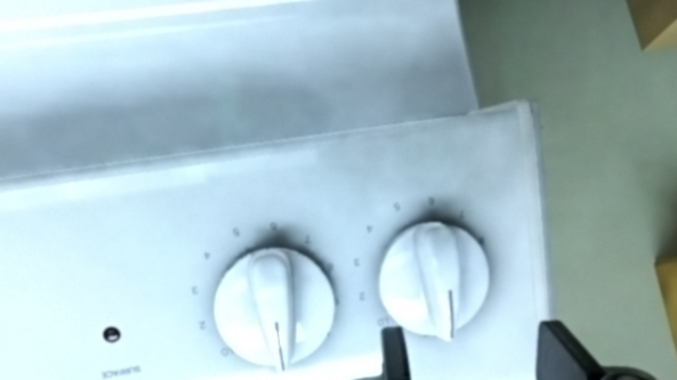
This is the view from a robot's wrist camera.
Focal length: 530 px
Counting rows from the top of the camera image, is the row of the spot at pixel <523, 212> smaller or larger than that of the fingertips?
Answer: smaller
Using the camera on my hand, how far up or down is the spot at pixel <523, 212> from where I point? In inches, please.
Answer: 1.0 inches up
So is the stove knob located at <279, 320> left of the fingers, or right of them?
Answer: left
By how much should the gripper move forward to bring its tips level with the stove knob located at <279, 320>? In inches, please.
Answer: roughly 1.8 inches
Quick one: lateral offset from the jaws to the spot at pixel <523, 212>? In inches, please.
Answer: 1.7 inches to the right
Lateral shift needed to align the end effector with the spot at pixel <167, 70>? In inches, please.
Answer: 5.4 inches to the left
